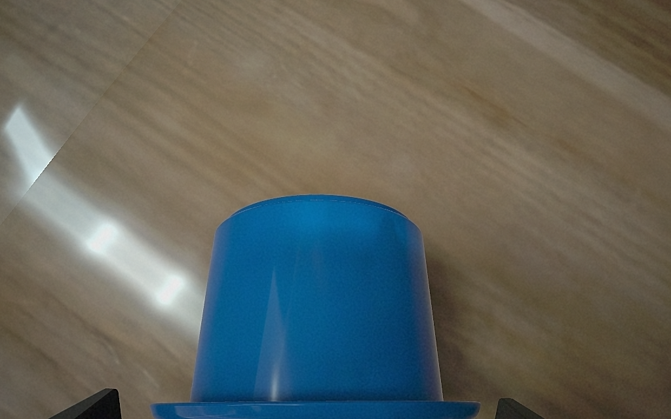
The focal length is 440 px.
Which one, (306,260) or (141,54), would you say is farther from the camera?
(141,54)

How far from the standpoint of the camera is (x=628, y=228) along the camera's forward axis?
16.1 cm

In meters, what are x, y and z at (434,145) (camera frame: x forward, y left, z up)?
(0.165, -0.037, 0.024)

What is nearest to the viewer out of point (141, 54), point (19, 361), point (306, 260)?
point (306, 260)

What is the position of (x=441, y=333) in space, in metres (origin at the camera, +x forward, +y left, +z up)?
(0.152, -0.036, -0.043)

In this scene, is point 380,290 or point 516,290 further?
point 516,290

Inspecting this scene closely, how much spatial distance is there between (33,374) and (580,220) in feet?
0.642

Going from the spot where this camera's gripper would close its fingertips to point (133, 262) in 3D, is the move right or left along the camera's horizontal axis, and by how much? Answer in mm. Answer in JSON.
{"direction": "left", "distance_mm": 64}

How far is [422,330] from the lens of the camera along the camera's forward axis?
0.100 m

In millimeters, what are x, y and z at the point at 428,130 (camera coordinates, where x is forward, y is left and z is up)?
(166, -35, 30)

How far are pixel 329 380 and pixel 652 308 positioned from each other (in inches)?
5.24

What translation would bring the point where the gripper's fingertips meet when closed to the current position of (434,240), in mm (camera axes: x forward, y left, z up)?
(51, -41, 38)

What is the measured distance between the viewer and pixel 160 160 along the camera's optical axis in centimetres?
16.1

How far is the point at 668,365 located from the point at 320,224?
138mm

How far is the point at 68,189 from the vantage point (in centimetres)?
15.8

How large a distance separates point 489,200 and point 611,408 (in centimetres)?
8.0

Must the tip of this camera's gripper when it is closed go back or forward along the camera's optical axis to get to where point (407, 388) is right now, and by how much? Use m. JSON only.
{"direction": "back", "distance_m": 0.017}

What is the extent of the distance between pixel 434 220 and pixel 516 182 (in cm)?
3.4

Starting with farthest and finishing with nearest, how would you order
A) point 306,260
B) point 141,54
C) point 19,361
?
point 141,54 → point 19,361 → point 306,260

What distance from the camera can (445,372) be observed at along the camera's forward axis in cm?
14.9

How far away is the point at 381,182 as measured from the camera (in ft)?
0.530

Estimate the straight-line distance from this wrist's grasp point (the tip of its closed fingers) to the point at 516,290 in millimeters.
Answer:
87

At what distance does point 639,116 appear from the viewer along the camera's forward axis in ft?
0.557

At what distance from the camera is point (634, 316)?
155 millimetres

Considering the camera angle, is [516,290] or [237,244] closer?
[237,244]

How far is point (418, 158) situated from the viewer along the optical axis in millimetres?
164

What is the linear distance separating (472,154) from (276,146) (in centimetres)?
7.3
